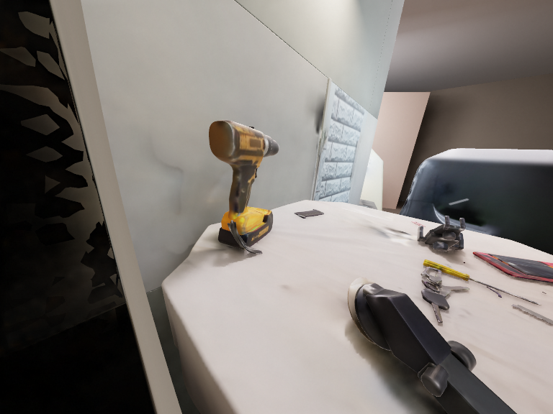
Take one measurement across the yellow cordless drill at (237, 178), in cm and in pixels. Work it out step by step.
Actual size ≈ 17.7 cm
Endpoints: (229, 230), (246, 126)
Apparent size = sqrt((246 - 229)^2 + (230 - 126)^2) = 105 px
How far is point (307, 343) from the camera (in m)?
0.166
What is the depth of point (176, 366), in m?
0.466
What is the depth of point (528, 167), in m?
0.791
